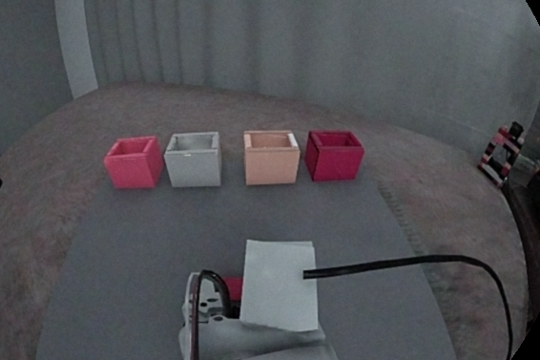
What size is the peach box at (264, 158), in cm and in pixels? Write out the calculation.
Actual size ≈ 6.3 cm
Opposite edges: (244, 158), (299, 158)
Size in the image = 299 − 244 = 55 px
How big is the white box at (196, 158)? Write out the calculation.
Actual size ≈ 6.6 cm
Opposite edges: (165, 160), (221, 158)
Size in the image = √((221 − 165)² + (160 − 158)²) = 56 px
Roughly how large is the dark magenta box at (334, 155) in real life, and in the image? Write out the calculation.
Actual size ≈ 6.6 cm
Opposite edges: (334, 130), (334, 180)
Size in the image = 180 − 130 = 50 px
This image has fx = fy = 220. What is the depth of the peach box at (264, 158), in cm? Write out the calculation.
Distance from the camera = focal length × actual size / size in the image = 220 × 6.3 / 55 = 25.2 cm
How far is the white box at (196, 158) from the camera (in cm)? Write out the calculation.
Distance from the camera = focal length × actual size / size in the image = 220 × 6.6 / 56 = 25.9 cm
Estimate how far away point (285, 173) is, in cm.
26.6
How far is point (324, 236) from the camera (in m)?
0.21
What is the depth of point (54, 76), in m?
1.10
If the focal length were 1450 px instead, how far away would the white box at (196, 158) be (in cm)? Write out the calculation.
Distance from the camera = focal length × actual size / size in the image = 1450 × 6.6 / 56 = 170.9 cm
